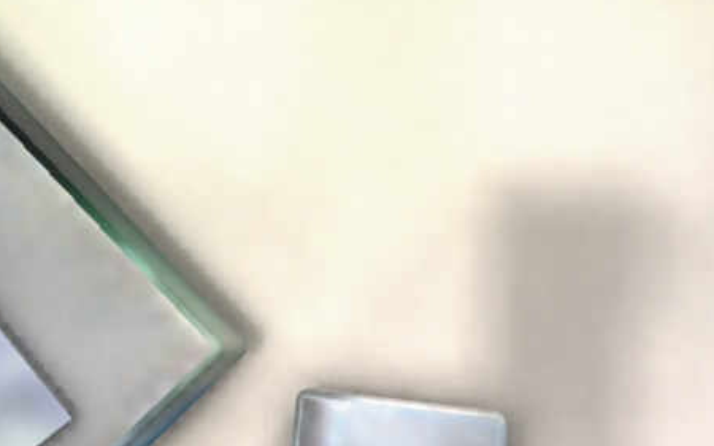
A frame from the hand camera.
the point at (583, 81) camera distance (cm): 14
deeper object, the point at (259, 132) vs the point at (113, 391): point at (259, 132)
camera-to-point at (467, 123) distance (cm): 14
